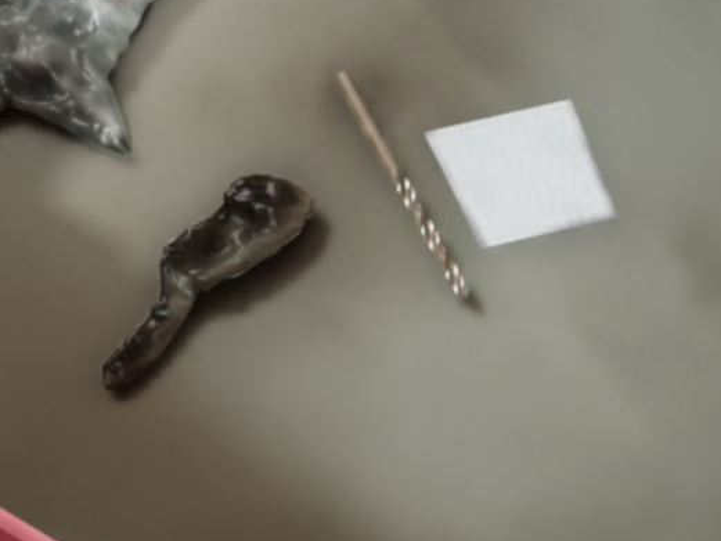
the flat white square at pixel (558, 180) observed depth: 560 mm
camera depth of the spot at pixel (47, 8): 561 mm
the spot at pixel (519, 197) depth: 558 mm
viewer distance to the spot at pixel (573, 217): 557 mm
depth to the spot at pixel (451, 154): 561 mm
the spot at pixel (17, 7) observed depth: 567 mm
